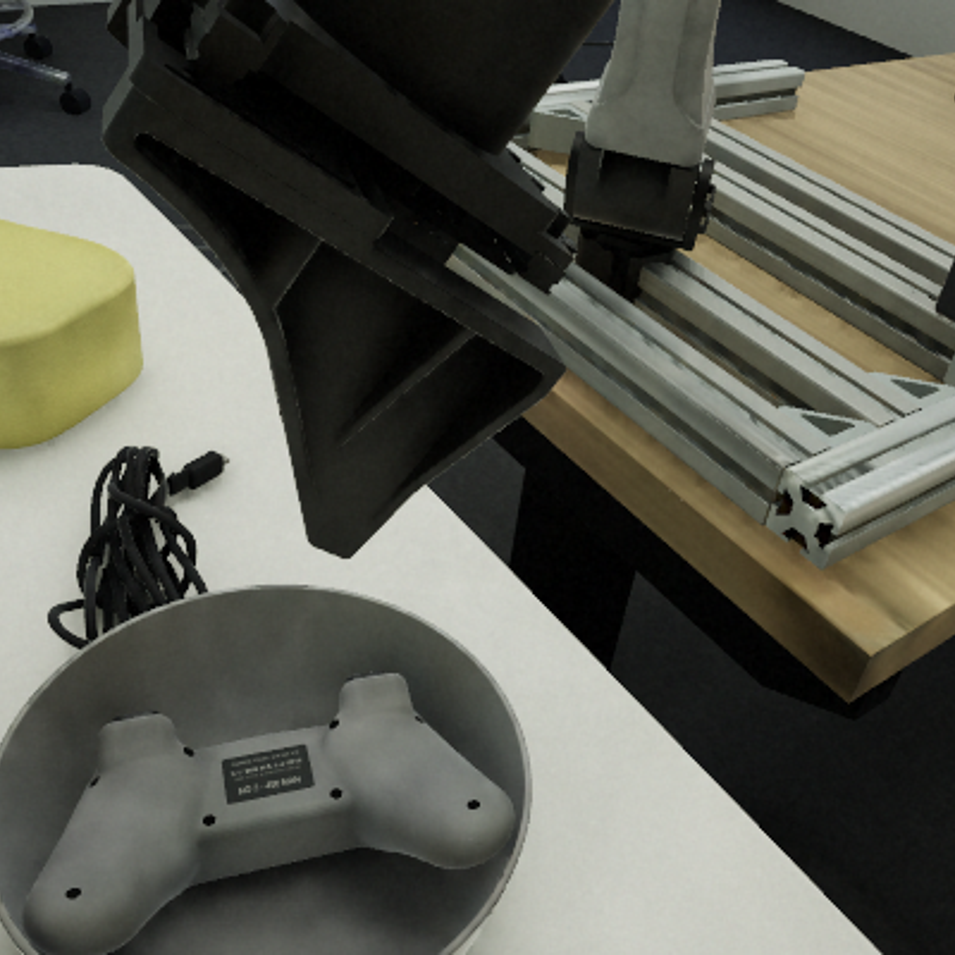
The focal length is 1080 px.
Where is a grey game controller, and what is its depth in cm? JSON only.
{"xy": [337, 786], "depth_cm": 37.2}
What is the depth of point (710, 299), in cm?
63.5
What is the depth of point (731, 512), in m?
0.539
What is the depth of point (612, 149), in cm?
58.9
